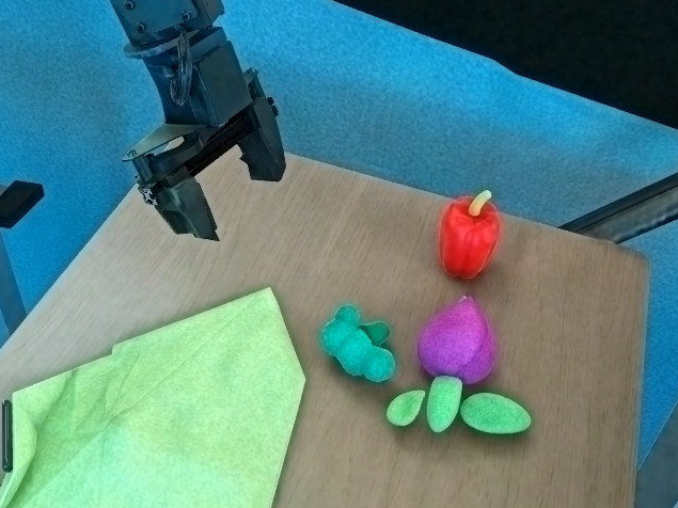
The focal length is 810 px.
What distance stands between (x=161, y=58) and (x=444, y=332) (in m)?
0.263

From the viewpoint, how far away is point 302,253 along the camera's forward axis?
659 millimetres

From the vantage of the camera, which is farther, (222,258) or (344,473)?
(222,258)

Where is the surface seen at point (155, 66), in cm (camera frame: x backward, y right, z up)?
(-42.5, -9.5, 9.7)

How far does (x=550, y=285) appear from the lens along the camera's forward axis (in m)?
0.651

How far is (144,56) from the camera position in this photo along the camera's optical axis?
1.359 feet

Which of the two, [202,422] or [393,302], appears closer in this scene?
[202,422]

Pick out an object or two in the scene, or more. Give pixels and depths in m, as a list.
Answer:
- green broccoli toy [350,347]: 0.556 m
- red bell pepper toy [474,217]: 0.630 m
- yellow green cloth [159,489]: 0.485 m
- purple plush turnip [455,363]: 0.551 m

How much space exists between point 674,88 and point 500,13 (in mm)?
182

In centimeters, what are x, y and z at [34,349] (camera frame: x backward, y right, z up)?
(-58.3, -20.8, -6.5)

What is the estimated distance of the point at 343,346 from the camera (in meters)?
0.559

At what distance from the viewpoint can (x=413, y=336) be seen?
60.8 cm

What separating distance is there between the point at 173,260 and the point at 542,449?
0.310m

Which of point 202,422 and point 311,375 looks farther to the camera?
point 311,375

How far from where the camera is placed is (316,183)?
71.7 centimetres

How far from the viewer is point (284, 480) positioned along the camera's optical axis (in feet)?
1.725

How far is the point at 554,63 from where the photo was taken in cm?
77.5

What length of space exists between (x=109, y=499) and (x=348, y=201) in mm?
320
